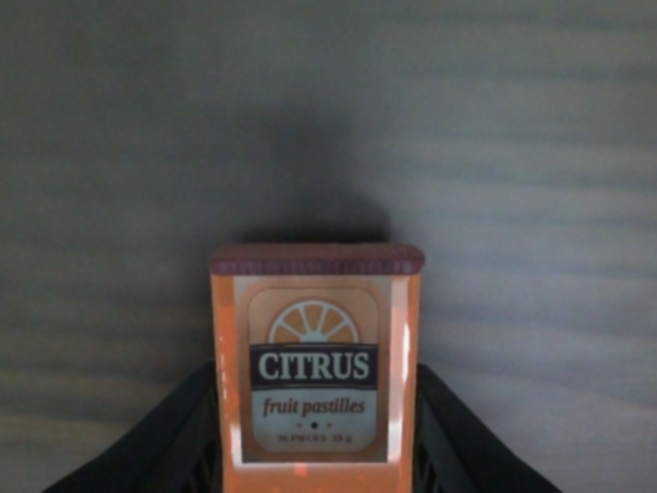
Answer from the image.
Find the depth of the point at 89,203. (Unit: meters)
0.101 meters
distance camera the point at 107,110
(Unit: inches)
3.8 inches
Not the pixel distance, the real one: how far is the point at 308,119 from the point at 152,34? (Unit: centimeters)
3.5 centimeters
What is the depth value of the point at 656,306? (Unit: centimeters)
10.7 centimeters
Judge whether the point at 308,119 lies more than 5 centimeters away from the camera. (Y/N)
Y
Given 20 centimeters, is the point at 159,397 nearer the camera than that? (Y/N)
Y
